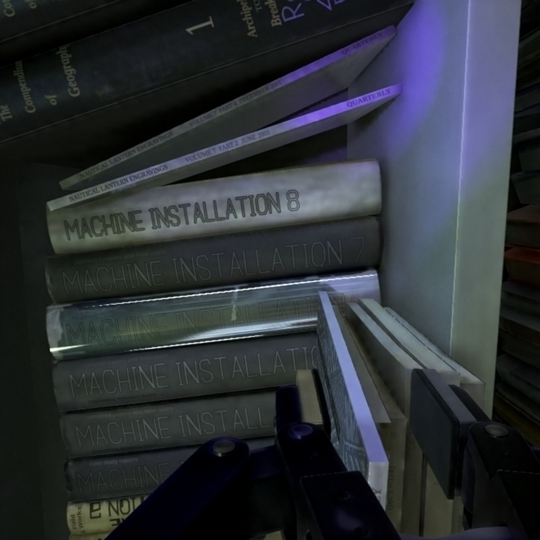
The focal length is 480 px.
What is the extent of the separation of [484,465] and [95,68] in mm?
281

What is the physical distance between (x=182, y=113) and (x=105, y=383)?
218mm

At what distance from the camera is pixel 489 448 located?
0.353ft

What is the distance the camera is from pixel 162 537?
8.3cm

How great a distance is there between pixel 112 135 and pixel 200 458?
12.67 inches

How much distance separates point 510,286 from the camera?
520mm

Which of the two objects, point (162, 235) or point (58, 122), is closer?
point (58, 122)

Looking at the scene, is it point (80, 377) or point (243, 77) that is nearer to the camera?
point (243, 77)

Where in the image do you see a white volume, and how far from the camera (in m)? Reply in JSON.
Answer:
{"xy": [283, 206], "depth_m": 0.361}

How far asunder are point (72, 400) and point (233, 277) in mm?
161

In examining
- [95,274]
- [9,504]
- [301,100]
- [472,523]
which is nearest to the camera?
[472,523]

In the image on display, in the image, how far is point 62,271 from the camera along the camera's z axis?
0.364 m

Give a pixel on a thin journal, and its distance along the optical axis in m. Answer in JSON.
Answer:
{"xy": [290, 130], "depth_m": 0.323}

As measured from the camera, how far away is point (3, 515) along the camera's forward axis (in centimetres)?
49.4

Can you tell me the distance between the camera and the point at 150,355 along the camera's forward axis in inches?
14.84

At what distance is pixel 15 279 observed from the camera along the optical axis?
1.702ft

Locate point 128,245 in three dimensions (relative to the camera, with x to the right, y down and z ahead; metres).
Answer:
(-0.108, -0.019, 0.371)

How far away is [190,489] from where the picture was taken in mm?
95

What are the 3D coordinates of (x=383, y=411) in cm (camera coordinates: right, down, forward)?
(4.3, 5.4, 18.4)
